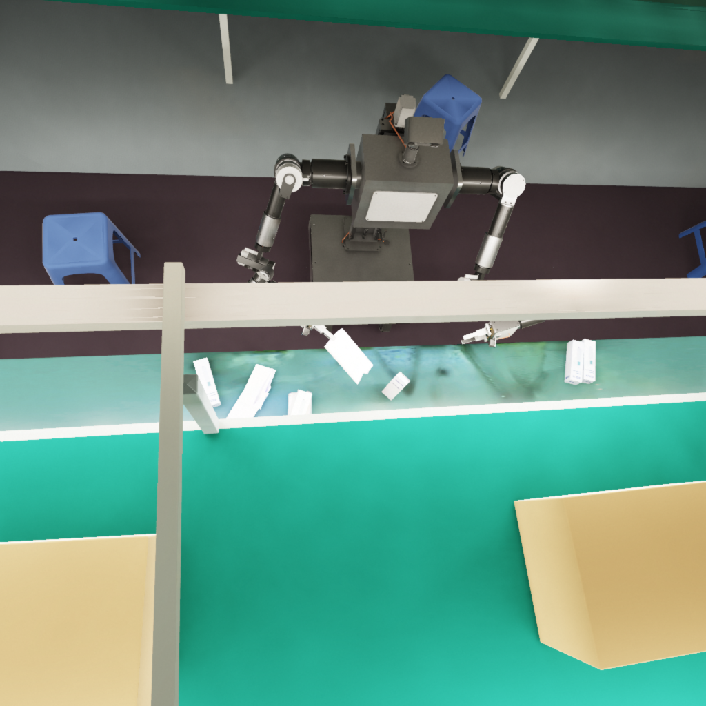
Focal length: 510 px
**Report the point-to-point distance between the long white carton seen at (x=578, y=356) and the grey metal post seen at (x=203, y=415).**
1.57 metres

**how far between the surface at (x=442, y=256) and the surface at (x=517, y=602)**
2.09 metres

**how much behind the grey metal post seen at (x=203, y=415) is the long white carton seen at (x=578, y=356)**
0.93 metres

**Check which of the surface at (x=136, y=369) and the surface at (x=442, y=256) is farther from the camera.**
The surface at (x=442, y=256)

